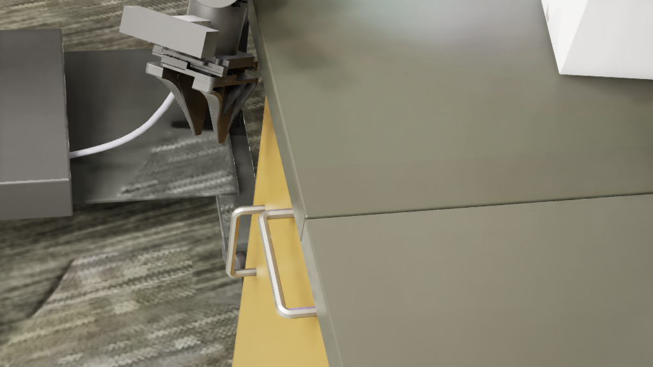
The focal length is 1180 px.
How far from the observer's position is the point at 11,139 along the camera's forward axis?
6.113 feet

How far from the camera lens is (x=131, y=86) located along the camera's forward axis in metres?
2.099

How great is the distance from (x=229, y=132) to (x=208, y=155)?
0.078 metres

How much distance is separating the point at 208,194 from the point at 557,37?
892 millimetres

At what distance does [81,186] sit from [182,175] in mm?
166

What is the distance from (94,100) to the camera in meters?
2.064

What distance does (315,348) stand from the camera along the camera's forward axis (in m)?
1.119

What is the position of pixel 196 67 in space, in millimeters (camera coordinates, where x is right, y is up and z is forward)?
(-126, 112, 1143)

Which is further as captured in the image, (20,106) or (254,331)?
(20,106)

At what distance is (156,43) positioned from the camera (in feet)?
3.591

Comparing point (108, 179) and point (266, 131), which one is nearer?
point (266, 131)

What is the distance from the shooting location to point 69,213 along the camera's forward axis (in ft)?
6.171

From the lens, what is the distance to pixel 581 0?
3.703 feet

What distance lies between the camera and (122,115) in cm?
205.0

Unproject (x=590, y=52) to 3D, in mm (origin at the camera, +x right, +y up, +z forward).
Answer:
(260, 129, 1163)

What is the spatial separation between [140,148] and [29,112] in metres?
0.199

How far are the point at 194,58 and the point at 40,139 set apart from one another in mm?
801

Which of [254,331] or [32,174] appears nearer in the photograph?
[254,331]

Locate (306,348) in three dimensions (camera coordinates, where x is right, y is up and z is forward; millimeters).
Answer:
(-20, -162, 1164)

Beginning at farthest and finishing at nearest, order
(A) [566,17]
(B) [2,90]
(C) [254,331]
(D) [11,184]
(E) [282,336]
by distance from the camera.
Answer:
(B) [2,90] > (D) [11,184] > (C) [254,331] > (E) [282,336] > (A) [566,17]

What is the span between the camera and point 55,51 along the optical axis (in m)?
2.006

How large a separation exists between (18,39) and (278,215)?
1008 mm

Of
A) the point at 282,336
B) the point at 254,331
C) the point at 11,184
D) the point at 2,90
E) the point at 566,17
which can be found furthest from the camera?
the point at 2,90
